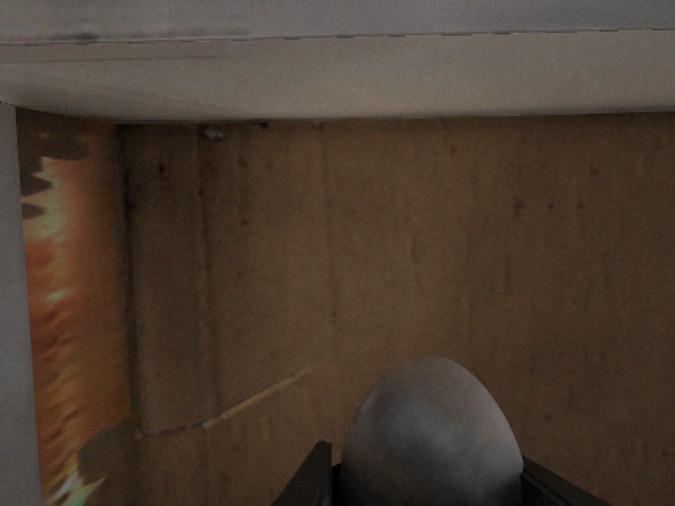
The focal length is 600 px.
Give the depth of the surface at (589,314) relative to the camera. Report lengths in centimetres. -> 18.9
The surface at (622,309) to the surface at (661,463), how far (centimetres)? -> 5.1
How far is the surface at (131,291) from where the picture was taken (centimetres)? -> 19.4
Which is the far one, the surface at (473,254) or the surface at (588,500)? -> surface at (473,254)
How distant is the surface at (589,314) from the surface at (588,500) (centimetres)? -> 11.9
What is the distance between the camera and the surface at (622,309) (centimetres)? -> 18.8
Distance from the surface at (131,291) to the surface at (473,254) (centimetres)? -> 11.0
